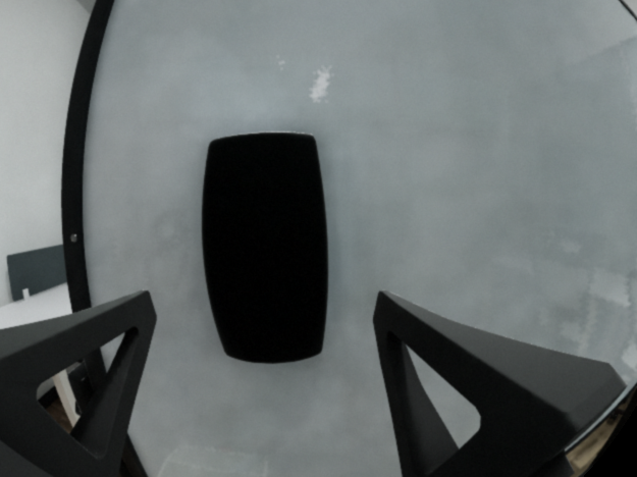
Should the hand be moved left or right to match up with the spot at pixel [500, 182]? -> right
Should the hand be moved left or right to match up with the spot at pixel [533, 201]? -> right
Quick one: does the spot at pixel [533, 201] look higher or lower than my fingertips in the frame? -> higher
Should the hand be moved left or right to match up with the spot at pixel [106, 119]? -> left
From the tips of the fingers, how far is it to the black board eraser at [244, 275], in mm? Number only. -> 19
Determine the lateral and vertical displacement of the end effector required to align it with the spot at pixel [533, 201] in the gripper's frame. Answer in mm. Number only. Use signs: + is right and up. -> (196, 16)
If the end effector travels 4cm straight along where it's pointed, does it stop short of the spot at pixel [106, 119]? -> yes
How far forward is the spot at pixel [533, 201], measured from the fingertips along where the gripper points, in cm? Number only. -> 7.0
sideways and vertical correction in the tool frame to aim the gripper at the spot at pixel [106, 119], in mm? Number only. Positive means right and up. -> (-108, 67)
